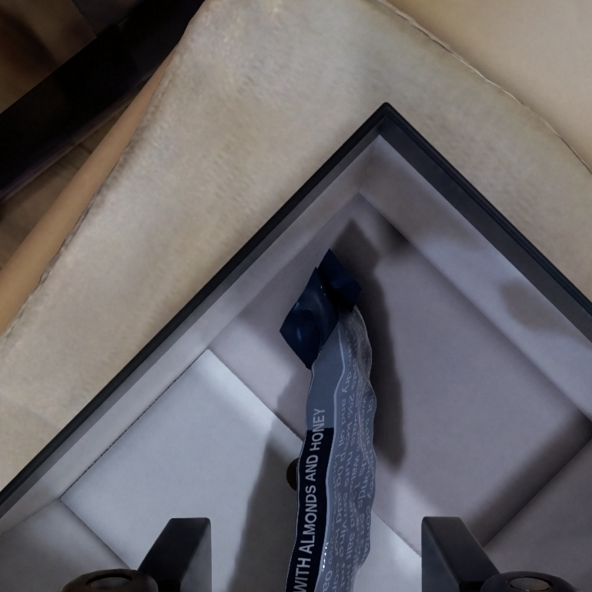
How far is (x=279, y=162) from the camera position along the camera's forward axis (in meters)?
0.276

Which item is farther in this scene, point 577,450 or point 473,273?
point 577,450

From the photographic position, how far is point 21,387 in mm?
276

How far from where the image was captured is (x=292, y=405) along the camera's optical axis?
268mm

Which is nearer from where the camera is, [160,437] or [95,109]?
[160,437]

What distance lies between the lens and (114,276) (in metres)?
0.276

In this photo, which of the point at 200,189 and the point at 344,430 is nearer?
the point at 344,430

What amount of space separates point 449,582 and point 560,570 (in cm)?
11.8

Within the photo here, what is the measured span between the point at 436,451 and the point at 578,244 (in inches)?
3.34

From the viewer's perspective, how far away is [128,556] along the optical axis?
266 mm

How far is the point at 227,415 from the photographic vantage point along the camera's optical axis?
26.7 cm

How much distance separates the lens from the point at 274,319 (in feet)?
0.883

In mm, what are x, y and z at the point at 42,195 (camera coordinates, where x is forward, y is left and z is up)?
(1068, 339, 135)

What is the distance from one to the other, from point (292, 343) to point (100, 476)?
0.261 feet

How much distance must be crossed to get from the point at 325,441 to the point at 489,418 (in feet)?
0.240

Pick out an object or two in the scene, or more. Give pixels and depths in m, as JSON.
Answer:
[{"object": "snack bar", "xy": [329, 556], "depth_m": 0.205}]

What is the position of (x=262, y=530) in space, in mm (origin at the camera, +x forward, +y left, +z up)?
(265, 11, -80)

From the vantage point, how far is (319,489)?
214 mm
